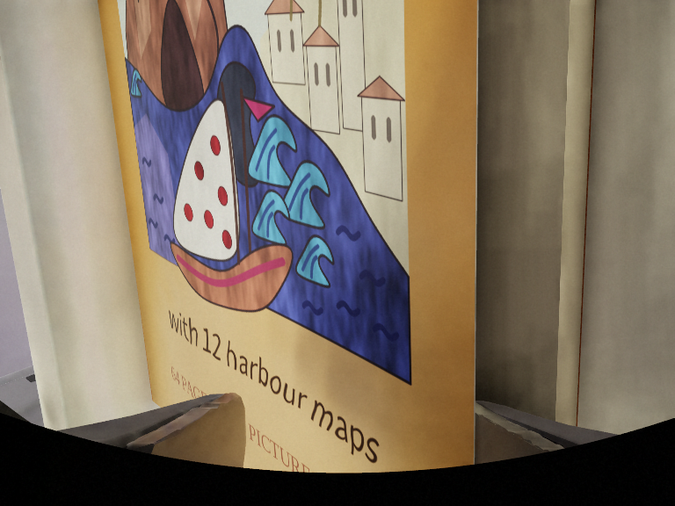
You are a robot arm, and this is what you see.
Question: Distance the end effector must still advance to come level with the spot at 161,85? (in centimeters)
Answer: around 6.6 centimeters

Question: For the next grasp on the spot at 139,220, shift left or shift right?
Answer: left

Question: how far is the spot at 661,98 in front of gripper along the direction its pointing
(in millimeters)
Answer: around 7 millimeters

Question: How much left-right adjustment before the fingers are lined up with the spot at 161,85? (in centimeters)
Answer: 3.9 centimeters to the left

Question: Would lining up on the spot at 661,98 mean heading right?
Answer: yes

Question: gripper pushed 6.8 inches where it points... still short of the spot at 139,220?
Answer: no

